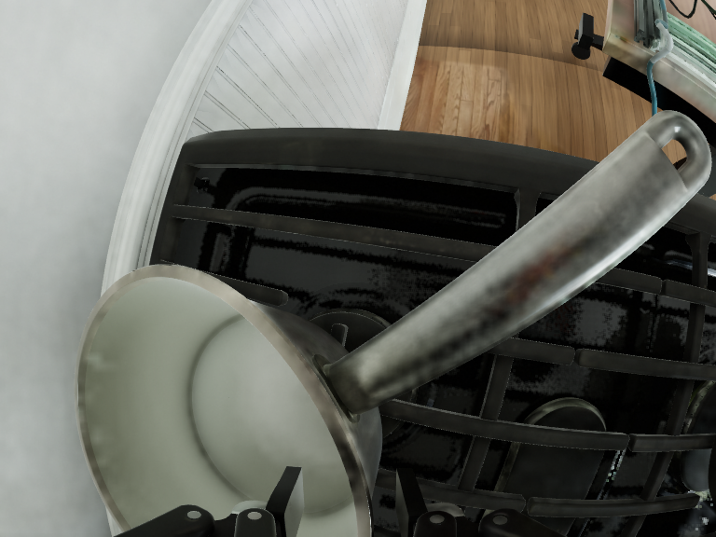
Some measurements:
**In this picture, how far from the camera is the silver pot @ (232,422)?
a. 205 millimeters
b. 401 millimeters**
a.

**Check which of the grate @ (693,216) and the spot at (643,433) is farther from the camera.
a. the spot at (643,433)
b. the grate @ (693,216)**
a.

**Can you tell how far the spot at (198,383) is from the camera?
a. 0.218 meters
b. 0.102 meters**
a.

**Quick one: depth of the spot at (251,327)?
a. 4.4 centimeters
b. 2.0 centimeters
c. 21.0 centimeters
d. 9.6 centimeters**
c.

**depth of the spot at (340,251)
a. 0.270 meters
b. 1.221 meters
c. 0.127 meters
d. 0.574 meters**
a.

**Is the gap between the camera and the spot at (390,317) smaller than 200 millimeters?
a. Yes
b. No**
b.

